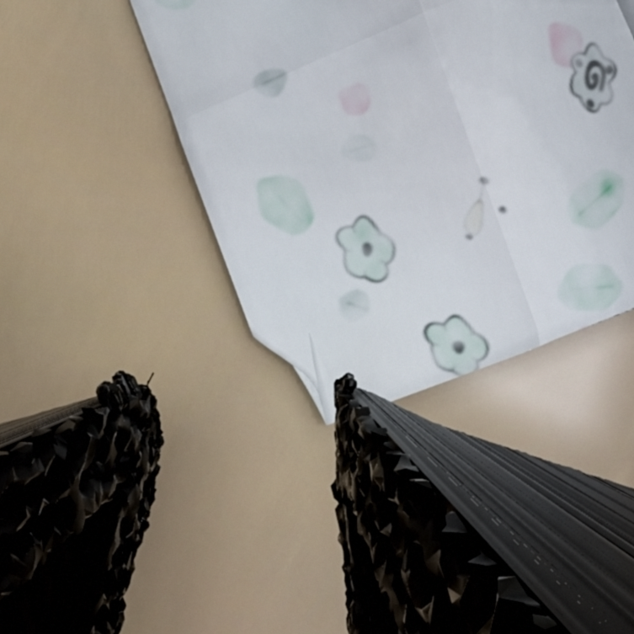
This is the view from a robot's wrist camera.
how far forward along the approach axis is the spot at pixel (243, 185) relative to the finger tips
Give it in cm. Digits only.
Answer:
8.0
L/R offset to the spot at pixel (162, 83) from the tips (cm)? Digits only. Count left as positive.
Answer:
3.1
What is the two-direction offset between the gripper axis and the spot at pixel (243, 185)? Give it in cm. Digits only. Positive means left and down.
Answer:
(0.6, -2.7)
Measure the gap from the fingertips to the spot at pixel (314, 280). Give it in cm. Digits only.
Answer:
7.0
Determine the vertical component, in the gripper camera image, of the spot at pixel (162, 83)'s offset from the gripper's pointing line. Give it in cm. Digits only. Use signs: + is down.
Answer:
-5.3
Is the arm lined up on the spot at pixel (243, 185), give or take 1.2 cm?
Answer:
no
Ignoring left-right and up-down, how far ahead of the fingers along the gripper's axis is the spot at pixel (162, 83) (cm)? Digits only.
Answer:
9.8
